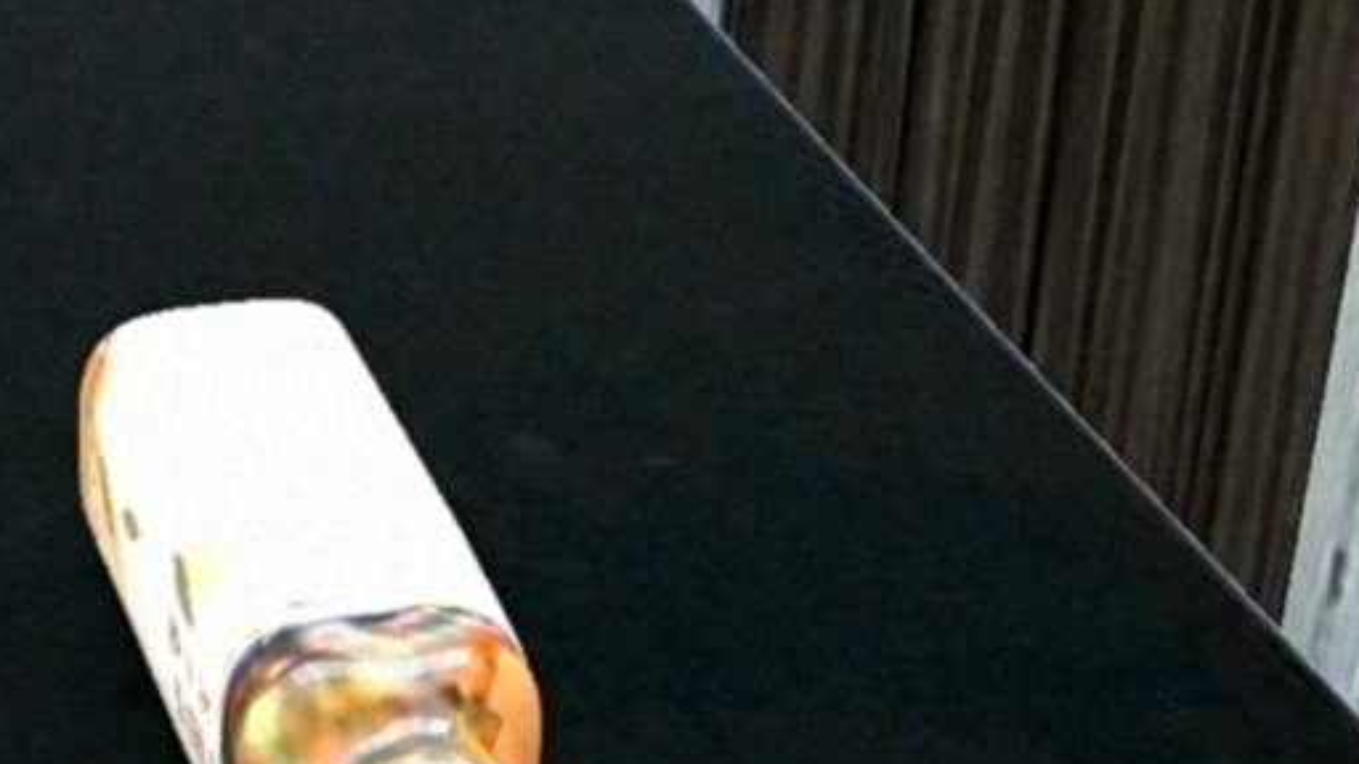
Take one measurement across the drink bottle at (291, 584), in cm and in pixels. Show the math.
Physical size ≈ 7.0 cm
Edge pixels: (145, 655), (448, 509)
Apparent size = √((448 − 145)² + (655 − 509)²) = 336 px
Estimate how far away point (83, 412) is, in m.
0.930
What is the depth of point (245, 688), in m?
0.831
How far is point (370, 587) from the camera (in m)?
0.842
